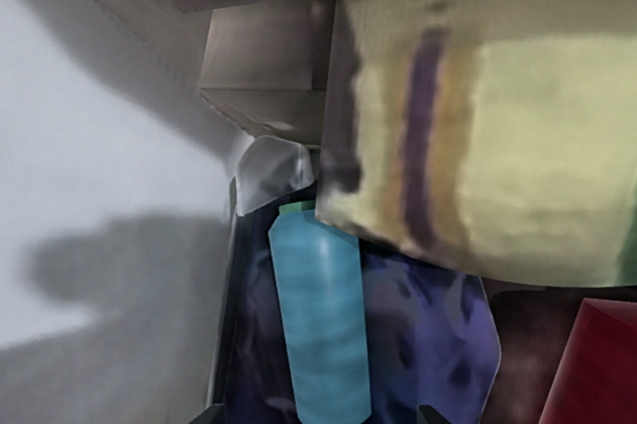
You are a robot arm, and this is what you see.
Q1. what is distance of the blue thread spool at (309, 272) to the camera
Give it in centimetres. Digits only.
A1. 13.2

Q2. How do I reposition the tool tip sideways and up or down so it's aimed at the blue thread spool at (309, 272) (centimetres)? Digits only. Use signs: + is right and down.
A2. -0.7, -3.6

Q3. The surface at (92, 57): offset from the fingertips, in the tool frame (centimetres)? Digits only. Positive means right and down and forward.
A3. -9.3, -12.9, +1.9

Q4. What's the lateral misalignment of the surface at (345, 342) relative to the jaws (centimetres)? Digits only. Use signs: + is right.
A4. +1.1

